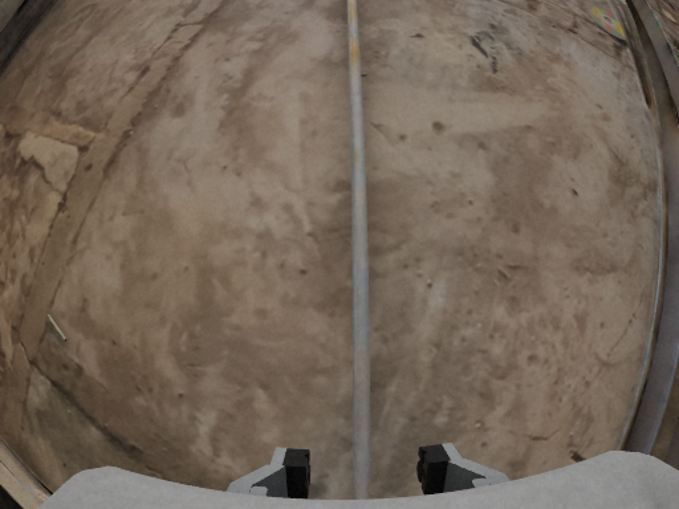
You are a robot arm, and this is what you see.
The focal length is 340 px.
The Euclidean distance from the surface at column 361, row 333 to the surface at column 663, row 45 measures 552 millimetres.
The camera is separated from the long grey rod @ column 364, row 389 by 207 millimetres.
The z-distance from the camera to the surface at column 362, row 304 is 222 millimetres.
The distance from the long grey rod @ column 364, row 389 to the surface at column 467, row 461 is 102 millimetres.
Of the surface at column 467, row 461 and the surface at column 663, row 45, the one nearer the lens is the surface at column 467, row 461.
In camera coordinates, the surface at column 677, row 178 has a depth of 249 millimetres.
